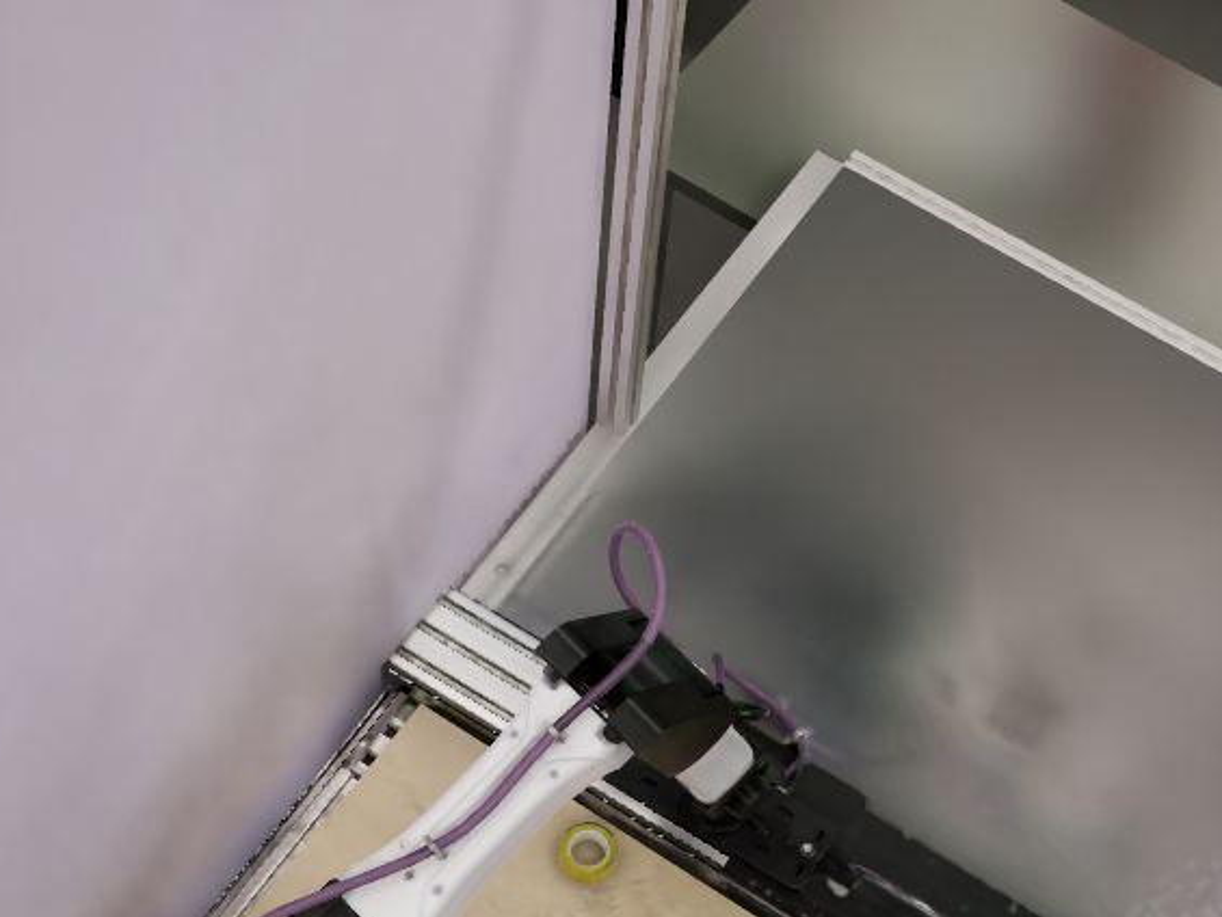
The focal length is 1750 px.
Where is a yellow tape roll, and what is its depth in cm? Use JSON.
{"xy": [578, 872], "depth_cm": 140.9}
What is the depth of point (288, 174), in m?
0.93
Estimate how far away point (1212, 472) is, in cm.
170.4
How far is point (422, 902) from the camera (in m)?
1.01
